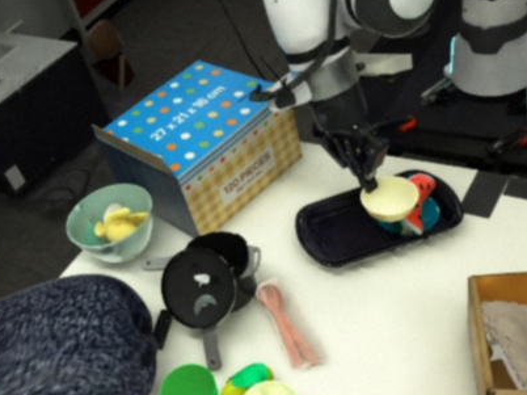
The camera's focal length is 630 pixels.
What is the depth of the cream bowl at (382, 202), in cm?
90.6
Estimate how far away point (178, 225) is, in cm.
116.8
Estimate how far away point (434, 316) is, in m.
0.90
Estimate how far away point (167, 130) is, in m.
1.14
